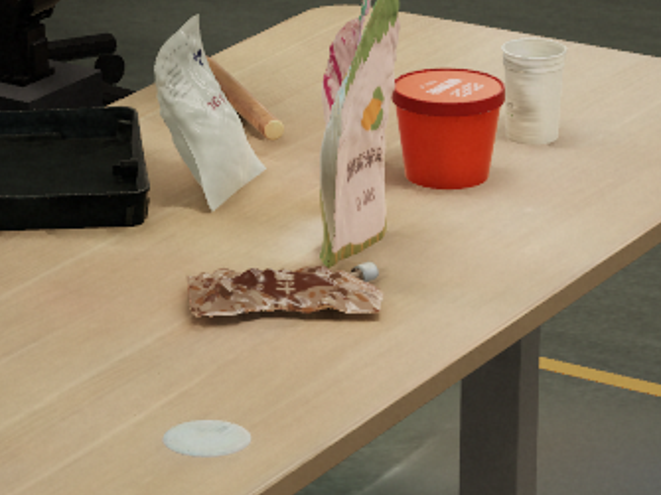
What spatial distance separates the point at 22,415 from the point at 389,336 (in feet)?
1.242

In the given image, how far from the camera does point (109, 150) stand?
147.52 inches

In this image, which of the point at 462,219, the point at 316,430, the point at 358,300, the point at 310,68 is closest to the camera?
the point at 316,430

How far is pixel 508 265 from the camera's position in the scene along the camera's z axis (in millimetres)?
3445

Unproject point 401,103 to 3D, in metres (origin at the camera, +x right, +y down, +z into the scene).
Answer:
(0.074, -0.150, 3.626)

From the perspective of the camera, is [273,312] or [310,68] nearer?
[273,312]

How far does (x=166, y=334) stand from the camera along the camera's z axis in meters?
3.275

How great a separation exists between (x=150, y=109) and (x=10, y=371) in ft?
2.492

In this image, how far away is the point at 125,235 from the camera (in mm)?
3520

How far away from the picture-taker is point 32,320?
10.849 feet

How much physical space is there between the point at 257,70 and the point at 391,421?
38.48 inches

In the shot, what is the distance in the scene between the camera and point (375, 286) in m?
3.358

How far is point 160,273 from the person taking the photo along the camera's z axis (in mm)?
3423

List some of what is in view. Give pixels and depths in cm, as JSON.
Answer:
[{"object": "brown spotted packet", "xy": [257, 288], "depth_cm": 332.8}, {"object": "white cup", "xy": [541, 70], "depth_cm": 374.8}, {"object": "round tub", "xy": [468, 154], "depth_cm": 363.3}, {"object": "white packet", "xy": [196, 117], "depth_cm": 357.7}]

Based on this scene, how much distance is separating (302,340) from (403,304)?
132mm

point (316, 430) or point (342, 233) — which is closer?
point (316, 430)

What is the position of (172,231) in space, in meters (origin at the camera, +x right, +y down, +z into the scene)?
(-0.160, -0.016, 3.531)

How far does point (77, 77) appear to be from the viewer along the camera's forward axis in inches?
157.73
